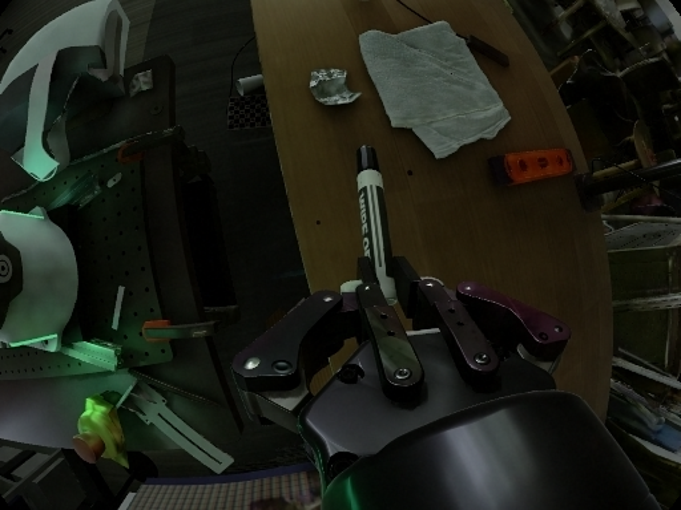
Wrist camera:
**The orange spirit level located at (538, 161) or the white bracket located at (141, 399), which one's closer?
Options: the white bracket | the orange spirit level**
the white bracket

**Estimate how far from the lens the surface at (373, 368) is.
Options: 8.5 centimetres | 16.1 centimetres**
8.5 centimetres

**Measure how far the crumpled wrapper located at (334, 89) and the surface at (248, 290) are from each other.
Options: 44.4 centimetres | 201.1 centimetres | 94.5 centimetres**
94.5 centimetres

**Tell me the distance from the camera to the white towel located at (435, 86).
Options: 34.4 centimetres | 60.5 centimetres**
34.4 centimetres

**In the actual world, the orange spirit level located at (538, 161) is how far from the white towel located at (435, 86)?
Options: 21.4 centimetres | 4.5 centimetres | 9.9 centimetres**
21.4 centimetres

